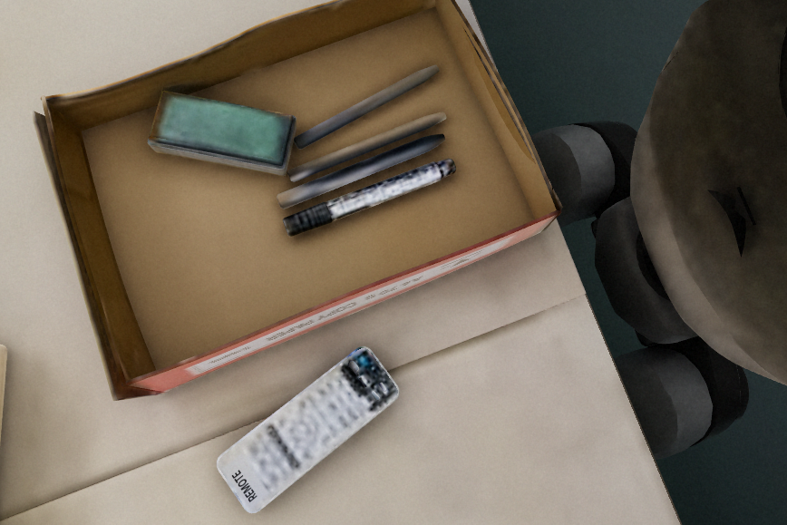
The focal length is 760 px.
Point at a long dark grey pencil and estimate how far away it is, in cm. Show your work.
Position in the image: (349, 118)
Endpoints: (295, 144), (437, 68)
Apparent span = √((437 − 295)² + (144 − 68)²) = 161 px
True span ≈ 13.8 cm
Distance = focal length × true span ÷ apparent span = 760 × 13.8 ÷ 161 = 65.1 cm
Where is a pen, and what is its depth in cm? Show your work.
Position in the image: (302, 190)
Endpoints: (278, 202), (444, 136)
Apparent span = √((444 − 278)² + (202 − 136)²) = 179 px
True span ≈ 14.6 cm
Distance = focal length × true span ÷ apparent span = 760 × 14.6 ÷ 179 = 62.0 cm
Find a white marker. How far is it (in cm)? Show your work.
Position in the image: (427, 171)
Endpoints: (329, 211), (455, 164)
Apparent span = √((455 − 329)² + (211 − 164)²) = 134 px
True span ≈ 10.9 cm
Distance = focal length × true span ÷ apparent span = 760 × 10.9 ÷ 134 = 61.8 cm
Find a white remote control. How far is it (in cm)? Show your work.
Position in the image: (312, 436)
Endpoints: (231, 489), (385, 369)
Apparent span = √((385 − 231)² + (489 − 369)²) = 195 px
True span ≈ 13.6 cm
Distance = focal length × true span ÷ apparent span = 760 × 13.6 ÷ 195 = 53.0 cm
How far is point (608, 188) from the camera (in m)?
0.726
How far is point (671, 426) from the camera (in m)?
0.661
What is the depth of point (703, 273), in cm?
41.0
